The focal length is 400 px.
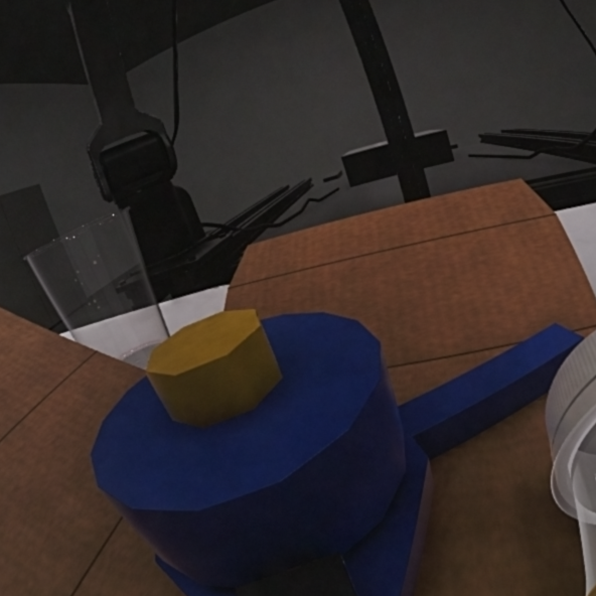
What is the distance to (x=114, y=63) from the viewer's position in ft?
1.19

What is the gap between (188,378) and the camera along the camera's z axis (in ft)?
0.23

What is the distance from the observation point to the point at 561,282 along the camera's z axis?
0.449 ft

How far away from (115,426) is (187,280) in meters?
0.35

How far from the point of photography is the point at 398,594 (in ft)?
0.19

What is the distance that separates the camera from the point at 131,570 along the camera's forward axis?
3.58 inches

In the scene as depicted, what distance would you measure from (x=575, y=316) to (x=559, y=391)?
0.09m

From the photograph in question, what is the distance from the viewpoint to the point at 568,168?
42.5cm

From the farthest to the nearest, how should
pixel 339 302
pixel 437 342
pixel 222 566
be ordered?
pixel 339 302 > pixel 437 342 > pixel 222 566

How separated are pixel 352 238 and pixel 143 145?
33.0 cm

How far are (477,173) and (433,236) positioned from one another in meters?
0.46

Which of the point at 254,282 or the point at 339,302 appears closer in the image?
the point at 339,302

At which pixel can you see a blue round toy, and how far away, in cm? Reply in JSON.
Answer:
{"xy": [242, 476], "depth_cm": 5.9}

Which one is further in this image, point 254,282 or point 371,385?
point 254,282

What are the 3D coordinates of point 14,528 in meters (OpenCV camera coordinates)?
(-0.096, 0.076, 0.096)

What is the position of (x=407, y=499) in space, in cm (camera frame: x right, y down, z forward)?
(2.3, 4.4, 7.7)

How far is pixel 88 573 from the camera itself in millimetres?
92

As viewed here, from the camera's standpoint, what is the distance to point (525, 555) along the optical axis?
0.206 ft
